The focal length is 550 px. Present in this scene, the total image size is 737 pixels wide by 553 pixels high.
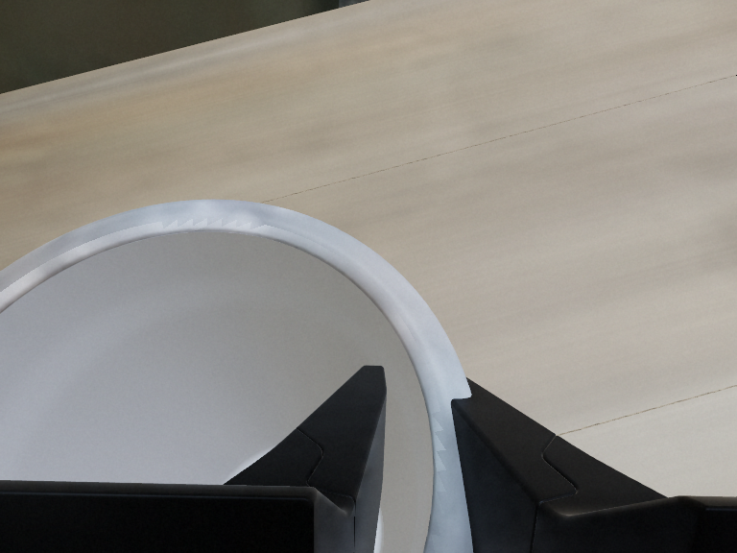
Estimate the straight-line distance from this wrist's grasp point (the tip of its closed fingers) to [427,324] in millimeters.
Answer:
21

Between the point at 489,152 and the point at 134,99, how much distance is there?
22.7 centimetres

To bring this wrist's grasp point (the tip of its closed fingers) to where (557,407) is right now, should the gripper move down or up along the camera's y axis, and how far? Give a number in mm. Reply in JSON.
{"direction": "down", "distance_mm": 30}

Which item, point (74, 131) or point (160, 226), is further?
point (74, 131)

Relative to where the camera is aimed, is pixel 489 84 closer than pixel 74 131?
Yes

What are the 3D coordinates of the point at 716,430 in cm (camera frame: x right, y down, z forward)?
(13.4, 5.9, 21.2)

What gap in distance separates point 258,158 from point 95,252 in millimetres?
213

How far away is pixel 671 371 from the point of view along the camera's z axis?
226 mm

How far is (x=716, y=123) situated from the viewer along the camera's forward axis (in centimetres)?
28.7

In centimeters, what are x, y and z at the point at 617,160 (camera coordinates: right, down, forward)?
(12.8, -5.9, 28.3)

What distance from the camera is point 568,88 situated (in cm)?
31.2

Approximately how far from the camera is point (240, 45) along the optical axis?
367 mm

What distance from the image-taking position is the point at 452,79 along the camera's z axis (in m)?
0.327

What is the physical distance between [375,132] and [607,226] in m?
0.134

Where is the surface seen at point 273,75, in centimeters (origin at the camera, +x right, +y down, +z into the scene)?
(-6.0, -12.7, 34.7)

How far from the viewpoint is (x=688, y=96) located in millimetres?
299

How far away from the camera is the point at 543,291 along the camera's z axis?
250 mm

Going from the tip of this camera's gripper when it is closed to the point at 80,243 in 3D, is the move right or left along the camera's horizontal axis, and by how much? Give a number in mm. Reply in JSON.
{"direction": "left", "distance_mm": 63}

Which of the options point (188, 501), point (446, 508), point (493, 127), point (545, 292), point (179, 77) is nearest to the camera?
point (188, 501)

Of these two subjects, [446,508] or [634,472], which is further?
[634,472]

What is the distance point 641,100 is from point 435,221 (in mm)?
137

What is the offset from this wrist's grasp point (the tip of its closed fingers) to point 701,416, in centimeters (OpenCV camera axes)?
(12.4, 3.2, 10.6)

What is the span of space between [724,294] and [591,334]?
61mm

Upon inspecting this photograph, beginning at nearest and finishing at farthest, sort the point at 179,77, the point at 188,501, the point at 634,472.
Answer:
the point at 188,501
the point at 634,472
the point at 179,77

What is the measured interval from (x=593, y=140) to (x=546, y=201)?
0.158ft

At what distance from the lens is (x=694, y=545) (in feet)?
0.114

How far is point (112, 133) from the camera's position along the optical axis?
338mm
